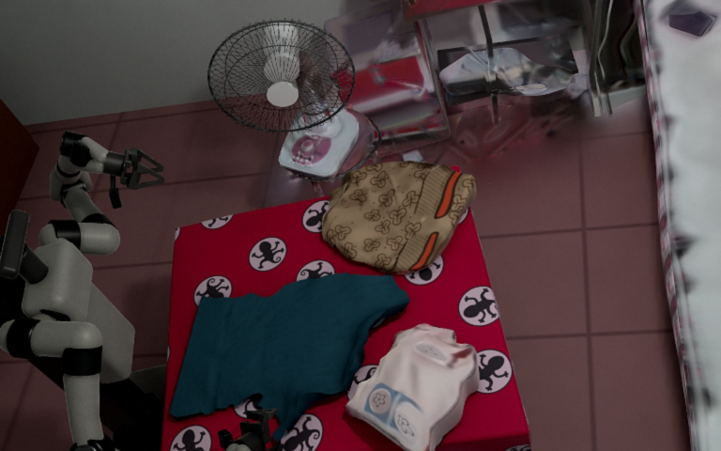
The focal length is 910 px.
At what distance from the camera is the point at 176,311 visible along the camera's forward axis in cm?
260.1

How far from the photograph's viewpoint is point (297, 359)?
2.363m

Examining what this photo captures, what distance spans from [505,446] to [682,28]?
137.2 cm

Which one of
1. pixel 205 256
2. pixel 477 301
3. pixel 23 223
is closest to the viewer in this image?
pixel 23 223

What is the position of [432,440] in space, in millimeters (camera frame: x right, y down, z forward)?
(163, 487, 2062)

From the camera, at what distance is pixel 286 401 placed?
7.497 feet

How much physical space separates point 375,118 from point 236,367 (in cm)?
124.2

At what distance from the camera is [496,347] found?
224.1 centimetres

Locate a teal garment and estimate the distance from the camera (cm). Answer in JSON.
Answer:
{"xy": [264, 347], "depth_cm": 241.5}

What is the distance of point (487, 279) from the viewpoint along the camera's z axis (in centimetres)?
236.7

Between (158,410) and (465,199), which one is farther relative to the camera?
(158,410)

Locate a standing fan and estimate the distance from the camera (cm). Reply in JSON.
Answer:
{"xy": [274, 93], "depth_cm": 257.5}

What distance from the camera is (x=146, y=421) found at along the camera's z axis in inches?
106.10

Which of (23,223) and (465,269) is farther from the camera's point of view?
(465,269)

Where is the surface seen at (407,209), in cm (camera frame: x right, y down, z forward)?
(13.1, -4.3, 251.6)

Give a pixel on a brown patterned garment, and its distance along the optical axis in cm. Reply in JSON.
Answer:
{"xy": [426, 196], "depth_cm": 250.2}

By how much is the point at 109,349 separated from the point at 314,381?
0.532 meters

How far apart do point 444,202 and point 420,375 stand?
53.9 cm

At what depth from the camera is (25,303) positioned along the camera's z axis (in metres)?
2.118

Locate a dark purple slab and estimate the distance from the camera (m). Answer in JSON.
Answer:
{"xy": [687, 24], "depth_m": 2.691}

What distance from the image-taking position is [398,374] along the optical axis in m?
2.164
